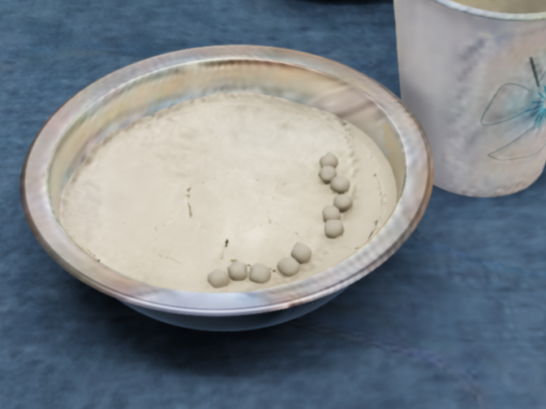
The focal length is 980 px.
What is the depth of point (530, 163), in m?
0.353
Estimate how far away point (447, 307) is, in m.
0.318
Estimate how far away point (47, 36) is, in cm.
46.7
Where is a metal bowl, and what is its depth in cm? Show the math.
Location: (65, 161)
Opposite edges: (20, 187), (432, 187)
Size in the image = 432 − 20 = 412 px
Actual size ≈ 13.2 cm
Distance from the camera = focal length × actual size / size in the image = 980 × 13.2 / 412 = 31.4 cm
